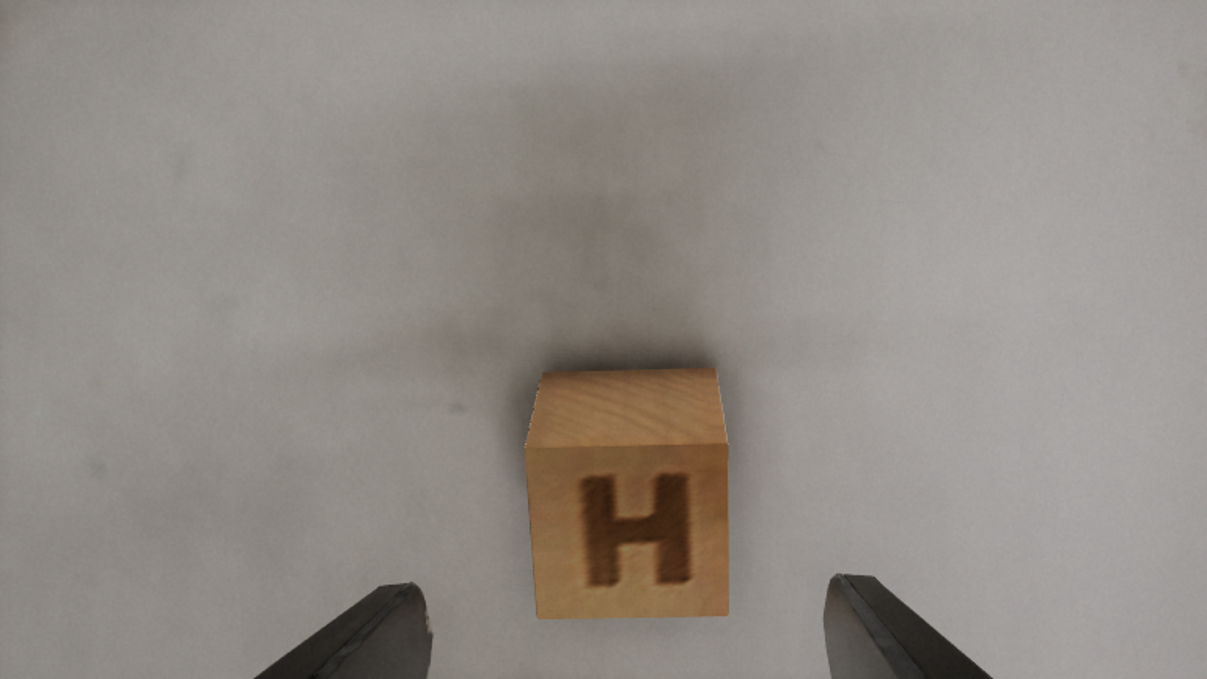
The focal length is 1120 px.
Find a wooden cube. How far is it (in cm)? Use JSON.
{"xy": [597, 546], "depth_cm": 16.7}
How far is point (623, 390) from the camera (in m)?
0.180
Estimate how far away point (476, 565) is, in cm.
20.3
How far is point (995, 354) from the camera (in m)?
0.186
